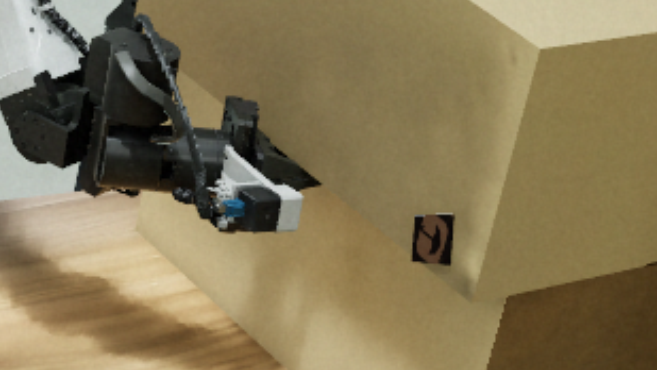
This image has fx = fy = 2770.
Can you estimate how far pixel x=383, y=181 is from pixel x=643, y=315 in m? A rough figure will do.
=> 0.3
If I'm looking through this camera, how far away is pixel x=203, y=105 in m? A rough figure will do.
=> 2.5
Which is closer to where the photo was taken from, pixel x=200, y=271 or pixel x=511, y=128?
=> pixel x=511, y=128
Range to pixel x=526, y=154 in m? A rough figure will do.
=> 2.1
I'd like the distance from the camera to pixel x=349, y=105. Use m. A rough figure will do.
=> 2.3
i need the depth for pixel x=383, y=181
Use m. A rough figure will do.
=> 2.2
